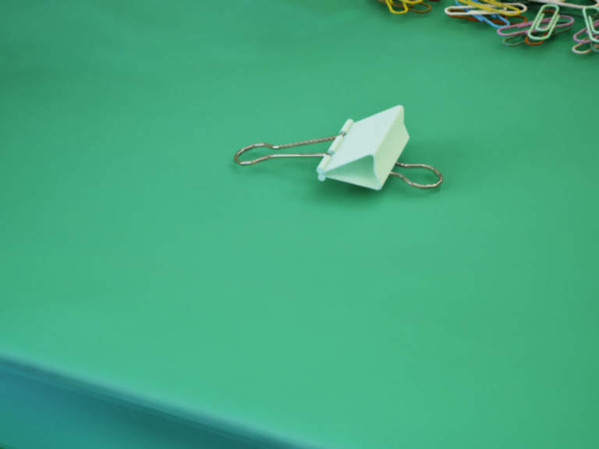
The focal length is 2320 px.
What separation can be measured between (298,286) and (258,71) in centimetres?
13.6

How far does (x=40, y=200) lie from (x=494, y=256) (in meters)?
0.135

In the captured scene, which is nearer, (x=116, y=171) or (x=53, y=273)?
(x=53, y=273)

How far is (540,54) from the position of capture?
0.758 meters

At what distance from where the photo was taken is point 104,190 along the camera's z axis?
0.683m

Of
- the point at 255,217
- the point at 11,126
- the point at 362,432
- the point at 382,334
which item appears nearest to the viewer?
the point at 362,432

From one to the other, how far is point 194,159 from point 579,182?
0.116 meters

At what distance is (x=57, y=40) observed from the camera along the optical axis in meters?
0.775

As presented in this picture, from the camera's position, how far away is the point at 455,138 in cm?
70.8

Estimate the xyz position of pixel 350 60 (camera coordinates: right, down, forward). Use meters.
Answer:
(0.017, -0.054, 0.757)

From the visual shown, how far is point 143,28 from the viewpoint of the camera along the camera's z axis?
0.782 m

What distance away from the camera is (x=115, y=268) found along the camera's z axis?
0.644m

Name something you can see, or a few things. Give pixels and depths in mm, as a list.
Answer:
- large binder clip [372,140]: 673 mm
- small yellow paper clip [467,2]: 779 mm

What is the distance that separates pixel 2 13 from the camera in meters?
0.795

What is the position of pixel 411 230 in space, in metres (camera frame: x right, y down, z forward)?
(0.032, 0.002, 0.659)

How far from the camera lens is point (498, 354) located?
23.69 inches

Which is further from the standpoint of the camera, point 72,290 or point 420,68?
point 420,68

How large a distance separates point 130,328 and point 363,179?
94 millimetres
